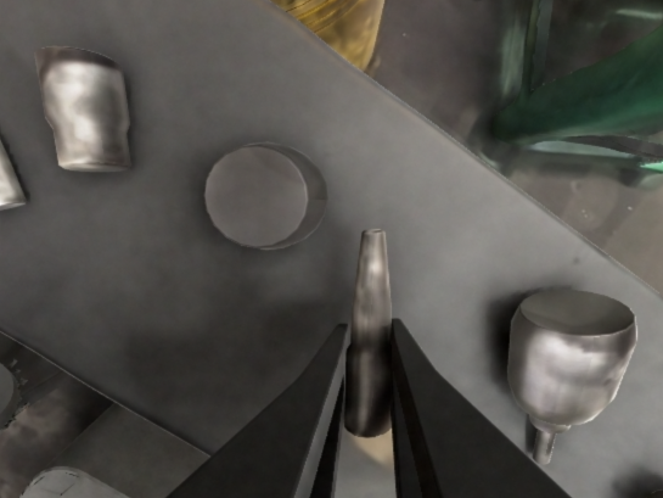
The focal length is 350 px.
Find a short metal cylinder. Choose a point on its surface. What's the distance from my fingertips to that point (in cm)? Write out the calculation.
Where the fingertips would meet: at (368, 337), depth ≈ 11.1 cm
Short metal cylinder: at (79, 96), depth ≈ 11.2 cm
Ahead = object depth - fingertip depth = 11.2 - 11.1 = 0.1 cm
Right of the fingertips ≈ -9.4 cm
Down from the fingertips ≈ -7.7 cm
Total distance = sqrt(ahead^2 + right^2 + down^2) = sqrt(0.1^2 + (-9.4)^2 + (-7.7)^2) = 12.2 cm
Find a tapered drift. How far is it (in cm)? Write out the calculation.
Pixel: (357, 421)
Edge pixels: (367, 229), (367, 438)
Span in pixels = 438 - 229 = 209 px
Real span ≈ 6.0 cm
Distance from the camera = focal length * real span / span in pixels = 350 * 6.0 / 209 = 10.0 cm
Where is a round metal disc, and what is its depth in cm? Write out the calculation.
Pixel: (263, 196)
Edge pixels: (205, 183), (325, 207)
Span in pixels = sqrt((325 - 205)^2 + (207 - 183)^2) = 122 px
Real span ≈ 4.2 cm
Distance from the camera = focal length * real span / span in pixels = 350 * 4.2 / 122 = 12.0 cm
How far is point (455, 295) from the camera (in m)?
0.146
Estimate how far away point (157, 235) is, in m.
0.138
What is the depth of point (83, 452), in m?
0.462
